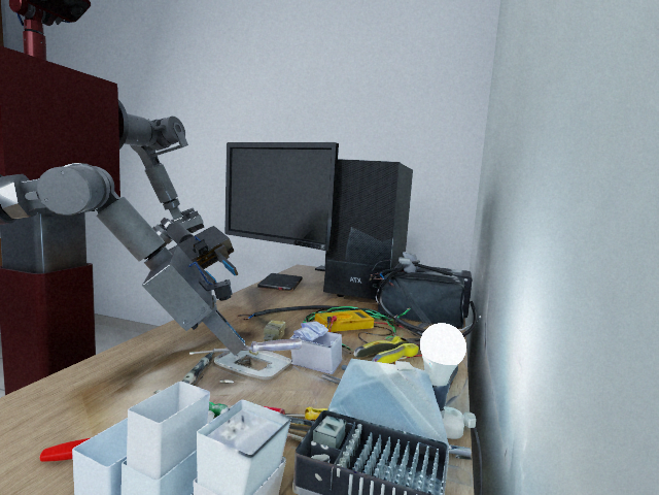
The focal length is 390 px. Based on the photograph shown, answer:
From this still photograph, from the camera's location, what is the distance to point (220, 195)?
238.6 cm

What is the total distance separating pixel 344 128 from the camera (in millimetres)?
2103

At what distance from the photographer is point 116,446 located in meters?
0.453

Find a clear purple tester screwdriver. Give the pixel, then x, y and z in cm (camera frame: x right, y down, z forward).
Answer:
(297, 341), at (-5.3, 15.3, 63.9)

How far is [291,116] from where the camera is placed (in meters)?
2.183

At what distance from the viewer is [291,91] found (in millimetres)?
2165

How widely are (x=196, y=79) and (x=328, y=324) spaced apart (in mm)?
2027

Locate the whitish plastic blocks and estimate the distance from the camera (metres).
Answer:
(313,328), 0.747 metres

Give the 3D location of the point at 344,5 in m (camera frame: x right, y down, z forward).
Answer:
(0.077, -1.241, 2.021)

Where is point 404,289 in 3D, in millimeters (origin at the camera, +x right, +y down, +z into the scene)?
(195, 109, 1029)

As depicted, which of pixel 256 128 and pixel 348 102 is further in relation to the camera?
pixel 256 128

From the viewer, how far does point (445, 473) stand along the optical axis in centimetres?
40.8

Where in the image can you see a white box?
(249,459)

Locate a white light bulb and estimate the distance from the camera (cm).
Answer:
[448, 352], 52.3 cm

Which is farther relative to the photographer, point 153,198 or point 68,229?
point 153,198

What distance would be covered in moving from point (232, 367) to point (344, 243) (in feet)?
1.761

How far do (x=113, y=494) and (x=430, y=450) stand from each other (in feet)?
1.118

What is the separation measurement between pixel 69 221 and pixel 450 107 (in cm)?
169.7

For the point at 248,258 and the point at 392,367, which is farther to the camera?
the point at 248,258

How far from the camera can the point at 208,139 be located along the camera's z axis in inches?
92.97

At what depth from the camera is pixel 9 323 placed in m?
0.863
